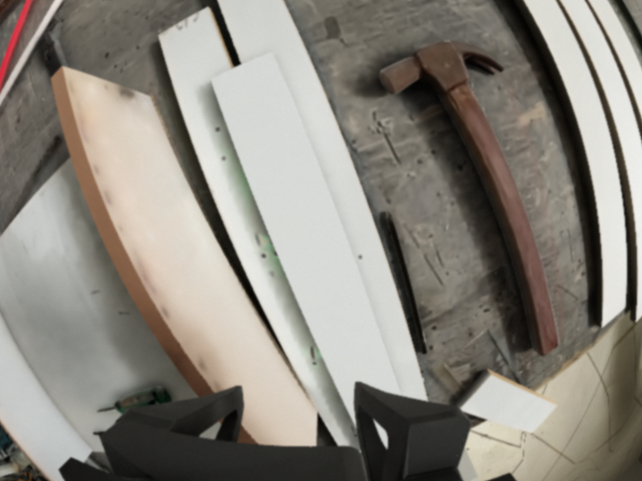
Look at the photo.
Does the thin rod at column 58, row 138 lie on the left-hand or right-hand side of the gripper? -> left
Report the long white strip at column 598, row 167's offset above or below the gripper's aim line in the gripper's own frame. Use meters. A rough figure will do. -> 0.15 m up
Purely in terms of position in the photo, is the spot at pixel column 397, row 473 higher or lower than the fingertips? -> lower
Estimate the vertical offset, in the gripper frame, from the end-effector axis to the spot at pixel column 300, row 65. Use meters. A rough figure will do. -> 0.23 m up
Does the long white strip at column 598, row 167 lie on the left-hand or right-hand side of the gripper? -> right
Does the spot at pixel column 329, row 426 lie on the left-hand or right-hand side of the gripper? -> right
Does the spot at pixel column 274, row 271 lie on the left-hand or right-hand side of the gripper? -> left
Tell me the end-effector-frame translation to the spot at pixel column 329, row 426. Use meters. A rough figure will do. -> 0.03 m right, then 0.16 m down, then 0.17 m forward
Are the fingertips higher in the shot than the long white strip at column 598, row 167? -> no
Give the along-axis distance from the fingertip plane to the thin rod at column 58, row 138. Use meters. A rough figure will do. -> ~0.15 m
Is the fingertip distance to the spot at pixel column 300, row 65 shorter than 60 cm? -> yes
